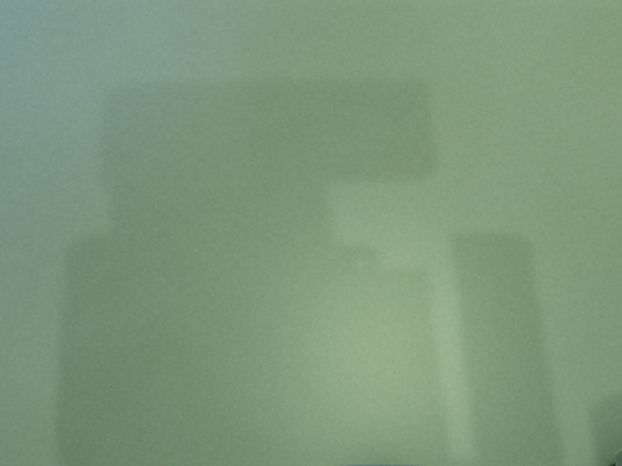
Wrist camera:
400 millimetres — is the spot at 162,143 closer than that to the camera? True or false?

True.

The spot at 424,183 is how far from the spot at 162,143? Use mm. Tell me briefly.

The distance from the spot at 162,143 to the spot at 424,183 is 87 millimetres.

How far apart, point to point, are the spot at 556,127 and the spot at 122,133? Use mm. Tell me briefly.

From the spot at 556,127 to the spot at 122,133 it is 142 millimetres.

